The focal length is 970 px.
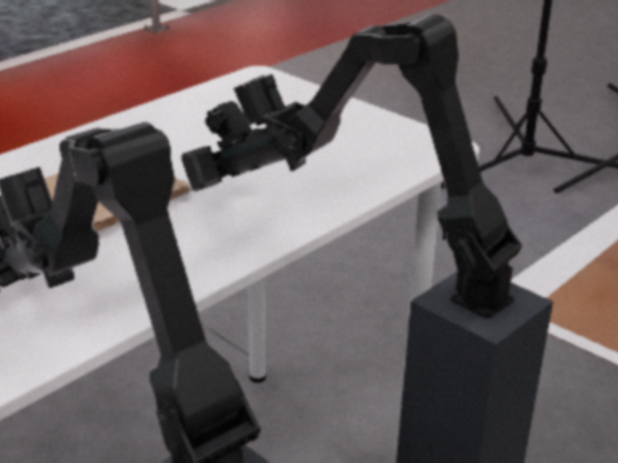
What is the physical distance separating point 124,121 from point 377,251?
1.293 metres

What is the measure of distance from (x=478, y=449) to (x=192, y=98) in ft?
3.097

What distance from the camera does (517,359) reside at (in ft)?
4.410

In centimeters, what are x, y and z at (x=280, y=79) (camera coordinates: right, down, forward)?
(-5.9, -32.1, 204.9)

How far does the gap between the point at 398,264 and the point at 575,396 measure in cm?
71.1

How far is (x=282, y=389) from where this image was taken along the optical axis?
2411 millimetres

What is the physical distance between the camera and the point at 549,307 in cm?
136.1

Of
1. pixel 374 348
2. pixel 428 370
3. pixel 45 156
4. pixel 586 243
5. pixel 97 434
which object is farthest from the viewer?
pixel 586 243

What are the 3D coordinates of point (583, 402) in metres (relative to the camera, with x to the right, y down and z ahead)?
(0.665, 0.416, 2.385)

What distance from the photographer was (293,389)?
7.912 ft

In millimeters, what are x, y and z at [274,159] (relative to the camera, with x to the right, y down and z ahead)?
(-52, -108, 1462)

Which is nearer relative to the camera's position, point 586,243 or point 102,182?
point 102,182

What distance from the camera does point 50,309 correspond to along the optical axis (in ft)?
4.309

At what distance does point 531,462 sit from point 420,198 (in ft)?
2.500

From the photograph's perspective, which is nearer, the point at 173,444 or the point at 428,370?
the point at 173,444

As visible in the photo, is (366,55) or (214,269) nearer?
(366,55)

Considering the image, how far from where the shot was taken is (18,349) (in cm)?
123.5

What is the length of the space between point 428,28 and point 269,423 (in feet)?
4.335

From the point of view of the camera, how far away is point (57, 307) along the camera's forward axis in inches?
51.85

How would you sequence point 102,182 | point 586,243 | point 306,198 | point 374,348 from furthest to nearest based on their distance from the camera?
point 586,243, point 374,348, point 306,198, point 102,182

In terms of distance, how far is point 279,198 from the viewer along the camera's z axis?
159.8 cm

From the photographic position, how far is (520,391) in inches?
54.98

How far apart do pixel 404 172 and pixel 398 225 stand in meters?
1.441
